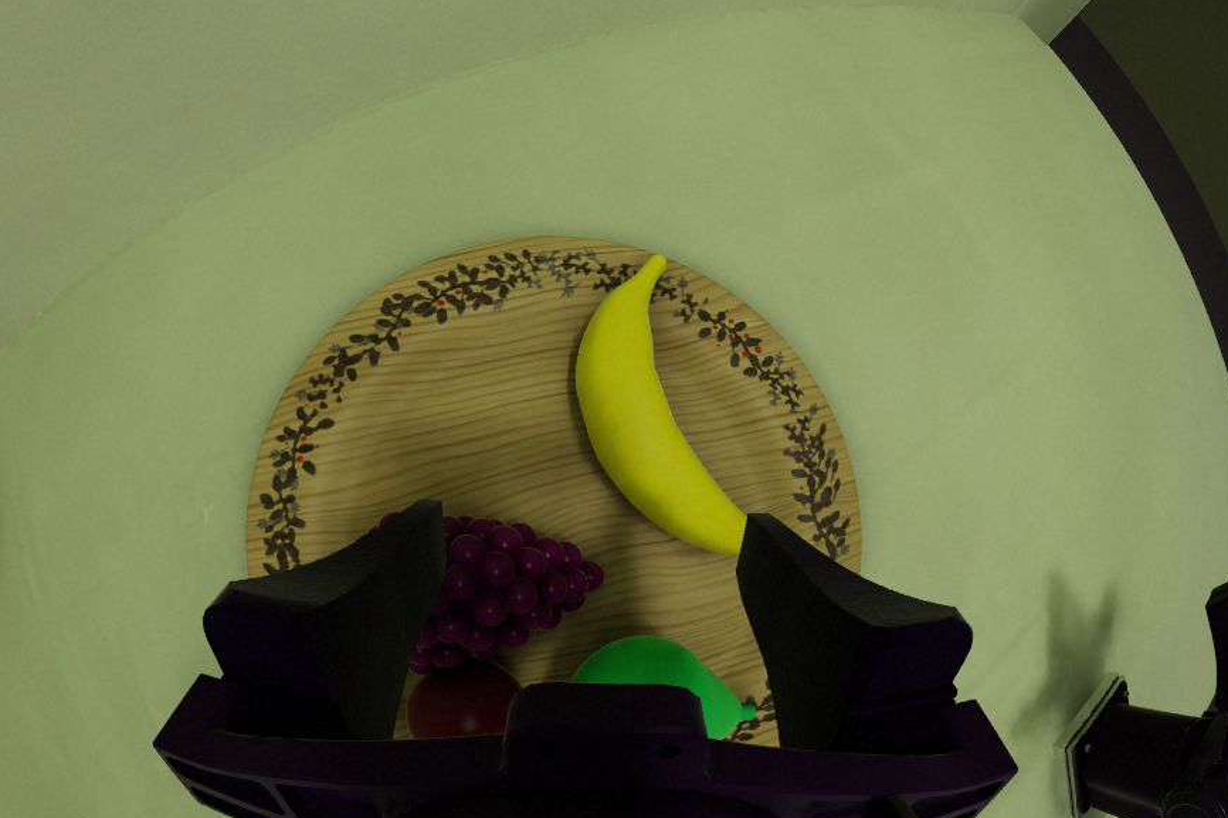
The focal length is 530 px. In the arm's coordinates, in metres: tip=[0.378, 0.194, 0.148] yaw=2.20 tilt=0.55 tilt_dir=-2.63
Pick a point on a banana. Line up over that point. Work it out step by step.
Banana: pixel (633, 440)
Spot straight below the gripper: (572, 529)
Offset right in the image ≈ 0.020 m
Offset up in the image ≈ 0.038 m
Image right, in the arm's axes = (cos(yaw), sin(yaw)) = (cos(2.20), sin(2.20)) = (-0.589, 0.808)
Image up, in the arm's axes = (-sin(yaw), cos(yaw)) = (-0.808, -0.589)
Move = offset right × image right + offset up × image up = 0.020 × (-0.589, 0.808) + 0.038 × (-0.808, -0.589) = (-0.042, -0.006) m
Goal = tip + move = (0.378, 0.194) + (-0.042, -0.006) = (0.336, 0.188) m
Distance to move = √((-0.042)² + (-0.006)²) = 0.042 m
Lined up already (within 0.02 m)? 0.042 ≥ 0.02, so no
